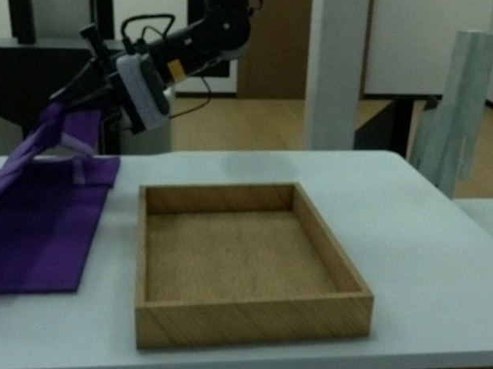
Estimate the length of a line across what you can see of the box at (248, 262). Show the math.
Physical size ≈ 21.1 cm
Edges: (135, 267), (349, 258)
Size in pixels = √((349 − 135)² + (267 − 258)²) = 214 px
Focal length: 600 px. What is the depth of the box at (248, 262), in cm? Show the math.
Depth = focal length × physical size ÷ size in pixels = 600 × 21.1 ÷ 214 = 59.2 cm
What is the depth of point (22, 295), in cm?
59.7
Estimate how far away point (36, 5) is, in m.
1.232
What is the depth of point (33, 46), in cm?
114.2
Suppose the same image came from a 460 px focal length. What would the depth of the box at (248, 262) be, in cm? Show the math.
Depth = focal length × physical size ÷ size in pixels = 460 × 21.1 ÷ 214 = 45.4 cm
